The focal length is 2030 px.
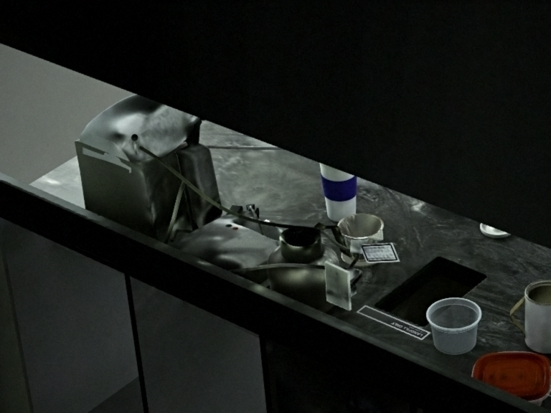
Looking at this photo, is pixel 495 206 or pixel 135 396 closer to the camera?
pixel 495 206

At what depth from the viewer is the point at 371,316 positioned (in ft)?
14.670

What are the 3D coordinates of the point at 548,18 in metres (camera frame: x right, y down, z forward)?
(0.469, -0.324, 3.482)

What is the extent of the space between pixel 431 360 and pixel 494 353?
15.3 centimetres

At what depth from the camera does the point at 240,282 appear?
4452mm

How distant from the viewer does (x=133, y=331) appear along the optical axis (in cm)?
481.7

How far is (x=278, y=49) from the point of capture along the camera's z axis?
13.092ft

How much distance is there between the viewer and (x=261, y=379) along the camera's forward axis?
5.257 m

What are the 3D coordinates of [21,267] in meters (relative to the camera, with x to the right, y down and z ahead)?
(-0.639, 0.155, 5.107)

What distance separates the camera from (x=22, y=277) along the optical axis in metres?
5.119

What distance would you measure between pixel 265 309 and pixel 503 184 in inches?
33.39

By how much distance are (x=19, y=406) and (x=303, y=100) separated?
5.378 feet

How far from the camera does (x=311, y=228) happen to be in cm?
445.7

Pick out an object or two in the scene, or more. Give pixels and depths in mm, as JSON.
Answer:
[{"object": "cord", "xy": [300, 264], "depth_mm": 4400}, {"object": "round clear plastic tub", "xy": [457, 314], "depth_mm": 4385}]

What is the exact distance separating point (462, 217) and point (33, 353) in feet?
3.982

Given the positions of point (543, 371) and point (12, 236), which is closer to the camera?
point (543, 371)

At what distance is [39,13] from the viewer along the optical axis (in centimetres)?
446.8
